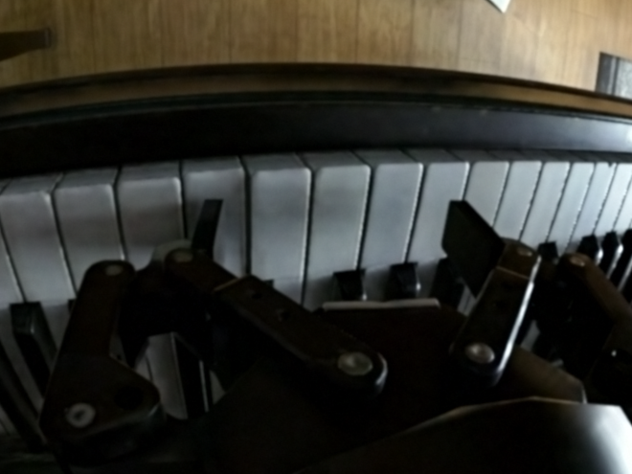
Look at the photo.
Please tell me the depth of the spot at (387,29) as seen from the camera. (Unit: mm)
about 879 millimeters
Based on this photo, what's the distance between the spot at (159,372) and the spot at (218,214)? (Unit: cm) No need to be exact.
about 9 centimeters
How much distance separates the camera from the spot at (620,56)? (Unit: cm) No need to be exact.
about 113 centimeters
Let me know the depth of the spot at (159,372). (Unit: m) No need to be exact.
about 0.18 meters
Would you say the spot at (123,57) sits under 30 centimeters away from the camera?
no
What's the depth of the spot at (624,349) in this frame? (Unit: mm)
about 84 millimeters
